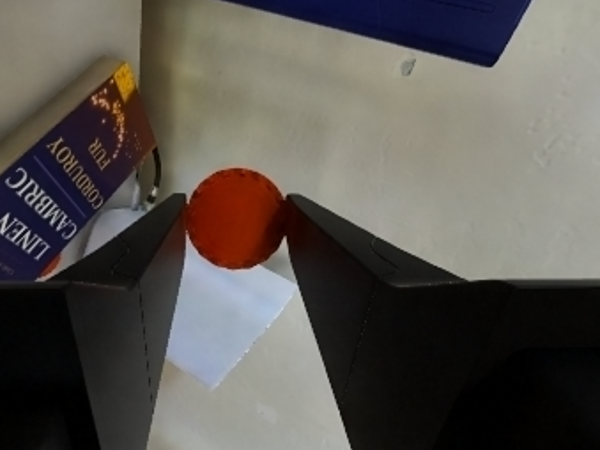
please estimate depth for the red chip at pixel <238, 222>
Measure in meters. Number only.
0.109
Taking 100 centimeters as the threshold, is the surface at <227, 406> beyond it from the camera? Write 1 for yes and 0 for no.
0
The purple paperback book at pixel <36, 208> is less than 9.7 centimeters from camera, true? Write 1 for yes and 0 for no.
0
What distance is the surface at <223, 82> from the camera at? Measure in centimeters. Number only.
33.1
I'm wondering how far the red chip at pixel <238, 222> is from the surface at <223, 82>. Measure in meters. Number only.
0.272
